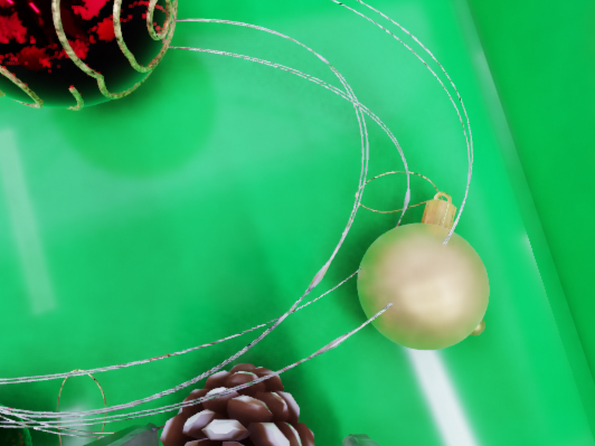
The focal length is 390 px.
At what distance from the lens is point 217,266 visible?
0.396ft

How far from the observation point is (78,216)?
0.122 meters

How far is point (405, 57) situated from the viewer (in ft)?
0.446

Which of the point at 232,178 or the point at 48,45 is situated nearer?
the point at 48,45

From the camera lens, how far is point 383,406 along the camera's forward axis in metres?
0.115

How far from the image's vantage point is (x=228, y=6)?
138 mm

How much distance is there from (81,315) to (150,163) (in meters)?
0.051

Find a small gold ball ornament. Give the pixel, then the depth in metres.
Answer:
[457, 295], 0.089 metres

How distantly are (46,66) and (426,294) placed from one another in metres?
0.101

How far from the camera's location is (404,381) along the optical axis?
0.116 m

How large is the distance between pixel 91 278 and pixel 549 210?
14.1cm

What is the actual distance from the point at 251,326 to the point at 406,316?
0.048 metres

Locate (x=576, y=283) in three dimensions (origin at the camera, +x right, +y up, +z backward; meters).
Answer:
(0.081, -0.017, -0.116)

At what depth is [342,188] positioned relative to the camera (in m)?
0.127

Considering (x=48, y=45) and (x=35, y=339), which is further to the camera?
(x=35, y=339)

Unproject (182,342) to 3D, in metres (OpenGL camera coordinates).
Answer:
(-0.034, -0.035, -0.116)

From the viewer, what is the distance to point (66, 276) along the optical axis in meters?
0.118

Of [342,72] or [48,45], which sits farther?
[342,72]
